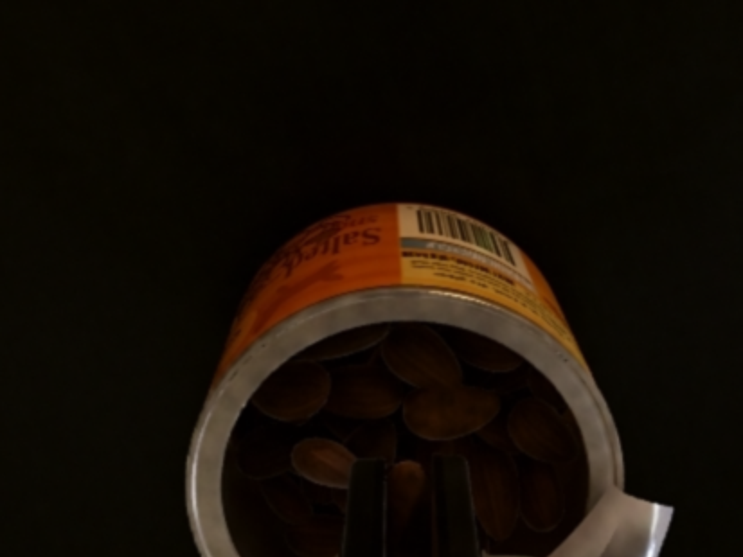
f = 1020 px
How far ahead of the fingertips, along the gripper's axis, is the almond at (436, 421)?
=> 3 centimeters
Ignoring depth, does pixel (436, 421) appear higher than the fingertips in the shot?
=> yes
